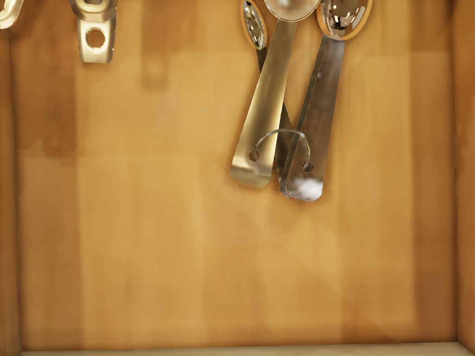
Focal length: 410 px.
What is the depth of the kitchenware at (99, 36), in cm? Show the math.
Physical size ~ 1.7 cm
Edge pixels: (77, 36), (115, 36)
Size in the image = 115 - 77 = 38 px
Distance from the camera = focal length * physical size / size in the image = 410 * 1.7 / 38 = 18.3 cm
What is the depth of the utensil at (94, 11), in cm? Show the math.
Physical size ~ 1.9 cm
Edge pixels: (72, 11), (115, 11)
Size in the image = 115 - 72 = 43 px
Distance from the camera = focal length * physical size / size in the image = 410 * 1.9 / 43 = 18.1 cm
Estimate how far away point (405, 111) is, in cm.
22.1
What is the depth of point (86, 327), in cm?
22.6
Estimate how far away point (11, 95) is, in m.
0.224
